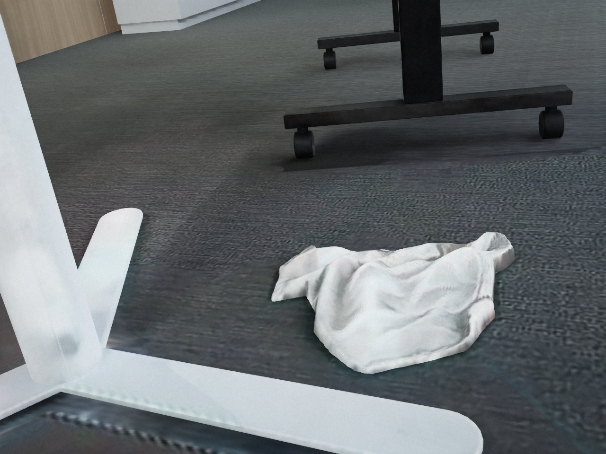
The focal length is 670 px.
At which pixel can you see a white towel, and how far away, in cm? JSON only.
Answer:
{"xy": [408, 284], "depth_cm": 89.7}

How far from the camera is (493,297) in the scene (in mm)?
860

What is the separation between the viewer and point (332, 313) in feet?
2.772

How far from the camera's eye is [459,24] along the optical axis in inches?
85.89

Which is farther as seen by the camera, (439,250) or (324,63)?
(324,63)

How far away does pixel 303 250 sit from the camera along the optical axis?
1025 millimetres

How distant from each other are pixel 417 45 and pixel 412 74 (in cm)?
6.0

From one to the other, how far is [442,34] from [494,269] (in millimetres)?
1443

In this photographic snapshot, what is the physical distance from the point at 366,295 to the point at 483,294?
14.4 centimetres

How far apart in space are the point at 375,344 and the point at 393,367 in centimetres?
3.6

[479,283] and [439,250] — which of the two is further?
[439,250]

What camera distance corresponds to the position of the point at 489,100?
1.356 meters

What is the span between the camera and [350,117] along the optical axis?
4.596 feet

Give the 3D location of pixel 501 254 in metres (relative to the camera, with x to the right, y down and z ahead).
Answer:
(0.276, 0.038, 0.927)

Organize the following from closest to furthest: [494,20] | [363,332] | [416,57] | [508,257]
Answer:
[363,332]
[508,257]
[416,57]
[494,20]

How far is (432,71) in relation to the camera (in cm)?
134.5

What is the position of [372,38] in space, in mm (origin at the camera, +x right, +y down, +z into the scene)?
(229, -622, 2201)

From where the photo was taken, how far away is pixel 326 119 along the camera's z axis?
1.407 metres
